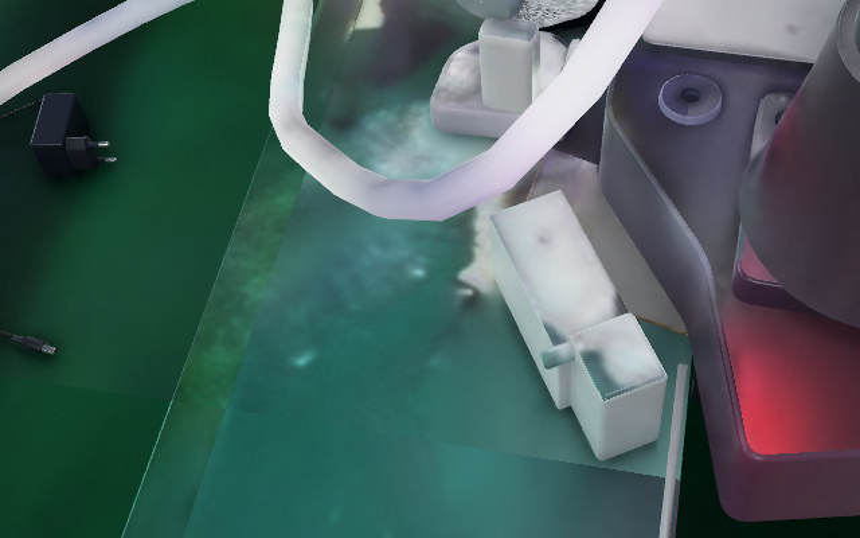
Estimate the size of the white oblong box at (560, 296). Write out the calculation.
True size ≈ 17.4 cm
Endpoints: (511, 207), (642, 446)
Size in pixels = √((642 - 511)² + (446 - 207)²) = 273 px
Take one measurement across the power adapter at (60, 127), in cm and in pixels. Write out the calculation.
True size ≈ 6.7 cm
Endpoints: (44, 94), (81, 168)
Size in pixels = √((81 - 44)² + (168 - 94)²) = 83 px
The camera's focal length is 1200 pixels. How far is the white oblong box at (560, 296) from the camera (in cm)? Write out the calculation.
Depth = focal length · true size / size in pixels = 1200 · 17.4 / 273 = 76.5 cm
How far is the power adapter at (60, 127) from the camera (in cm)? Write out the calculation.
Depth = focal length · true size / size in pixels = 1200 · 6.7 / 83 = 96.9 cm
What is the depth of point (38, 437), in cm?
81.0
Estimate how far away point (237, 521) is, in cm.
76.0
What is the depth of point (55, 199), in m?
0.93
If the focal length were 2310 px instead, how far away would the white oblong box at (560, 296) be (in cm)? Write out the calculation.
Depth = focal length · true size / size in pixels = 2310 · 17.4 / 273 = 147.2 cm
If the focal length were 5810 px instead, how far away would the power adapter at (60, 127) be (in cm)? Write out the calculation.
Depth = focal length · true size / size in pixels = 5810 · 6.7 / 83 = 469.0 cm
